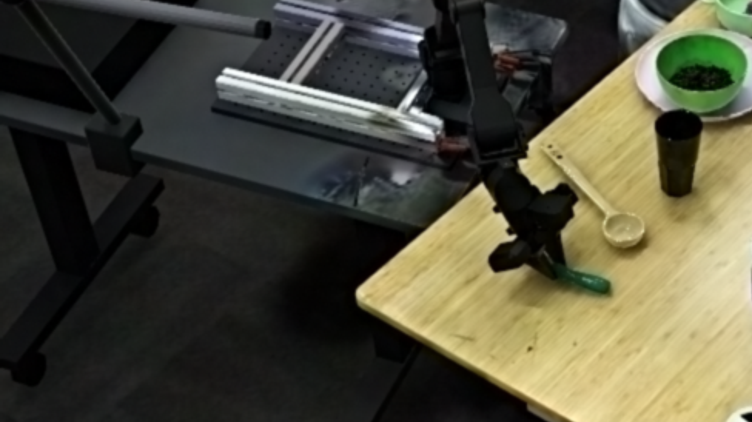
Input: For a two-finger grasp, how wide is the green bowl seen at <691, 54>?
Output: approx. 0.5 ft
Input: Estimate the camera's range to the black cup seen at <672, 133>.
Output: approx. 9.5 ft
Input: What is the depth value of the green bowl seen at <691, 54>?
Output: approx. 10.2 ft
